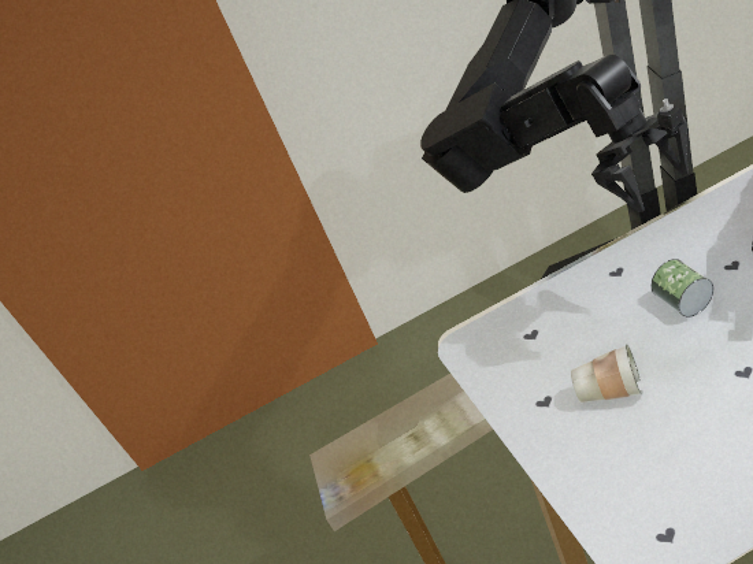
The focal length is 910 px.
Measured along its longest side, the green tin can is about eleven centimetres.
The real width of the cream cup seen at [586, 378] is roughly seven centimetres.
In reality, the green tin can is seven centimetres wide.
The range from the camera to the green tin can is one hundred fifty-five centimetres.
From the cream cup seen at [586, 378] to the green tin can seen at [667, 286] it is twenty-four centimetres.
